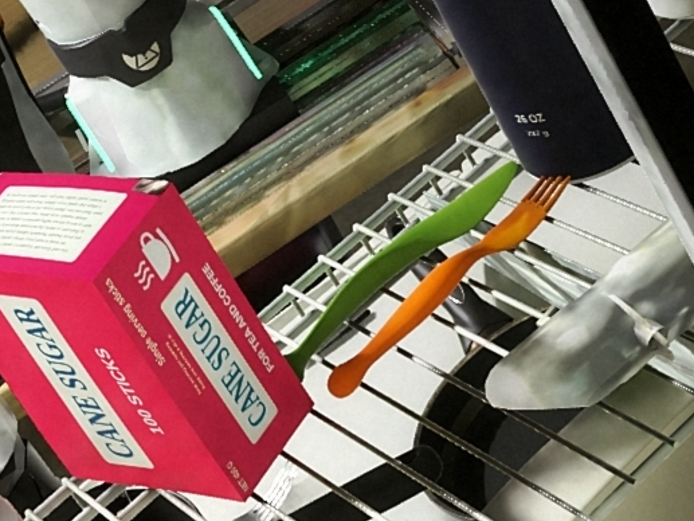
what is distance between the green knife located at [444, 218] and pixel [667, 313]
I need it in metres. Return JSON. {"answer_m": 0.19}
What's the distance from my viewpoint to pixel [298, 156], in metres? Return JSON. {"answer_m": 2.10}
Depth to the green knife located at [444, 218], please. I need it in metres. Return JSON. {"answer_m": 1.27}
